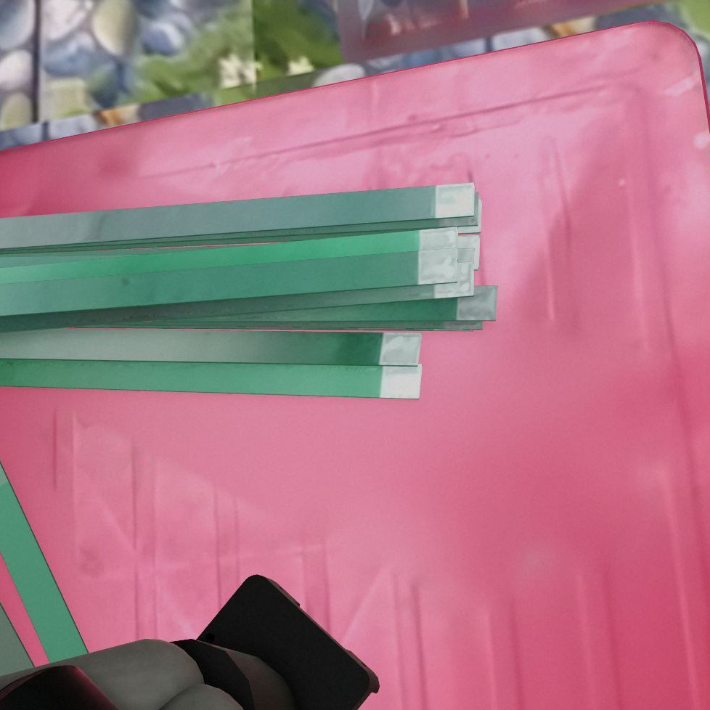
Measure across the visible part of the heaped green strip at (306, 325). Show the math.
Actual size ≈ 17.2 cm
Edges: (134, 325), (482, 325)
Size in pixels = 482 - 134 = 348 px
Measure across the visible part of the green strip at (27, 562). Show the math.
Actual size ≈ 1.9 cm
Edges: (8, 571), (44, 555)
Size in pixels = sqrt((44 - 8)^2 + (571 - 555)^2) = 39 px
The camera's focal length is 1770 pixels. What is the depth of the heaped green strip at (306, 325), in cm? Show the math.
Depth = focal length * actual size / size in pixels = 1770 * 17.2 / 348 = 87.5 cm
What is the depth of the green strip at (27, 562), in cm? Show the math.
Depth = focal length * actual size / size in pixels = 1770 * 1.9 / 39 = 86.2 cm
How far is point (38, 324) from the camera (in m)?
0.86
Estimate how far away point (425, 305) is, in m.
0.81
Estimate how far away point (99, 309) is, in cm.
85.3
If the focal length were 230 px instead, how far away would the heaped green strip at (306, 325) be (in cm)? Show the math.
Depth = focal length * actual size / size in pixels = 230 * 17.2 / 348 = 11.4 cm
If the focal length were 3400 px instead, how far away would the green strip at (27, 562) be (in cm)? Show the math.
Depth = focal length * actual size / size in pixels = 3400 * 1.9 / 39 = 165.6 cm
